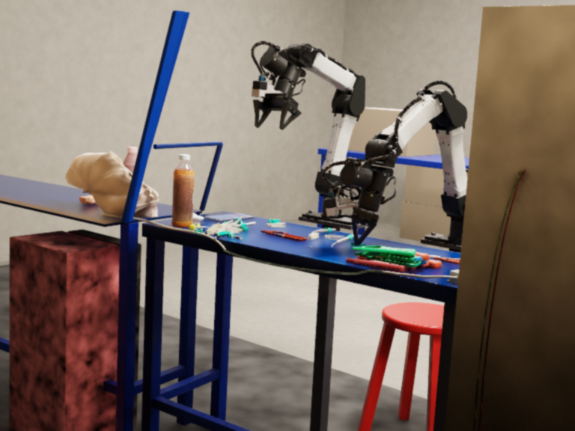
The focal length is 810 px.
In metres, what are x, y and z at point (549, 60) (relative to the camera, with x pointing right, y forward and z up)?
(0.488, 1.511, 0.289)

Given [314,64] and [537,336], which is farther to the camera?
[314,64]

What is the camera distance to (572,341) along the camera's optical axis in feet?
5.019

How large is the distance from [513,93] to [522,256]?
12.45 inches

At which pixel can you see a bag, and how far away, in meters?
(92, 167), 2.540 meters

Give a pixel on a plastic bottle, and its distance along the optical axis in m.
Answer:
(185,219), 2.356 m

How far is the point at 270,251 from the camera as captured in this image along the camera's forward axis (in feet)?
6.974

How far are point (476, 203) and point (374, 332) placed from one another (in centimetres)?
243.6

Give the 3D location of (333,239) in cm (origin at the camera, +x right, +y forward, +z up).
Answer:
(13.1, 231.2, -6.9)

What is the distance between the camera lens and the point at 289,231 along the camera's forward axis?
240.3 cm

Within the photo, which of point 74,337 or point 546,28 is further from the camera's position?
point 74,337

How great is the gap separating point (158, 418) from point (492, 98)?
1485mm

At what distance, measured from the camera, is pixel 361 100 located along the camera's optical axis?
8.395 ft

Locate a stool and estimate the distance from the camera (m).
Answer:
(420, 319), 2.624 m

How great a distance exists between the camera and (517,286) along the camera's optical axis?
159.0 centimetres

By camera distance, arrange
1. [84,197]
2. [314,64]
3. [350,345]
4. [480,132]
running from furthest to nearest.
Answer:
[350,345], [84,197], [314,64], [480,132]

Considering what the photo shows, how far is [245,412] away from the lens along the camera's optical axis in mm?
2925

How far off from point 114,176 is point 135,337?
0.503m

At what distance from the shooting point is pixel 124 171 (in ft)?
8.155

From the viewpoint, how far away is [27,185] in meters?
3.071
